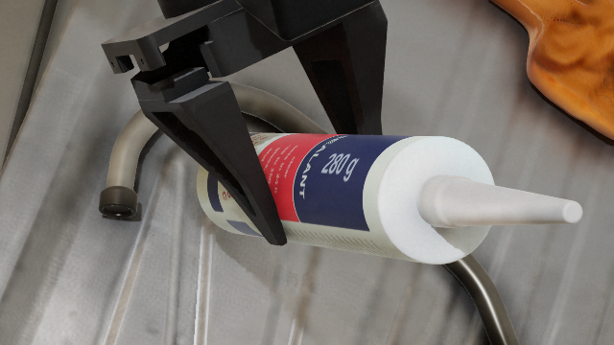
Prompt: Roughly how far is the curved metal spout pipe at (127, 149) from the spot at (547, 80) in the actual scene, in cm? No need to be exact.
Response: Somewhere around 21 cm.

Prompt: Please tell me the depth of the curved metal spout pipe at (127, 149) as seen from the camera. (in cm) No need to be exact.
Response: It's about 104 cm away.

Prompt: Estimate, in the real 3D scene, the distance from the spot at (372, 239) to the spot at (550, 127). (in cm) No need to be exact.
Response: My estimate is 31 cm.

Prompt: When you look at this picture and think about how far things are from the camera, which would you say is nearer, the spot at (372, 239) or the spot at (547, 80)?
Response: Looks like the spot at (372, 239).

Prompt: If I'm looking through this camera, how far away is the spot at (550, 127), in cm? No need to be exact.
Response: About 110 cm from the camera.

